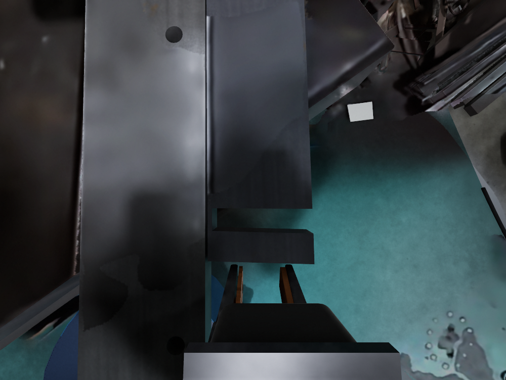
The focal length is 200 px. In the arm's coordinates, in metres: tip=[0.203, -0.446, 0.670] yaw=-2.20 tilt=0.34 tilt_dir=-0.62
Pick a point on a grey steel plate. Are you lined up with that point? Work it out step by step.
Grey steel plate: at (261, 33)
Spot straight below the gripper: (254, 208)
Offset right in the image ≈ 0.000 m
Offset up in the image ≈ 0.136 m
Image right, in the arm's axes = (cos(yaw), sin(yaw)) = (cos(-2.20), sin(-2.20)) = (-0.589, -0.808)
Image up, in the arm's axes = (-sin(yaw), cos(yaw)) = (0.808, -0.589)
Move = offset right × image right + offset up × image up = 0.000 × (-0.589, -0.808) + 0.136 × (0.808, -0.589) = (0.110, -0.080) m
Target = tip + move = (0.203, -0.446) + (0.110, -0.080) = (0.313, -0.526) m
Length of the move = √(0.110² + (-0.080)²) = 0.136 m
Lined up (within 0.02 m)? 0.136 ≥ 0.02, so no
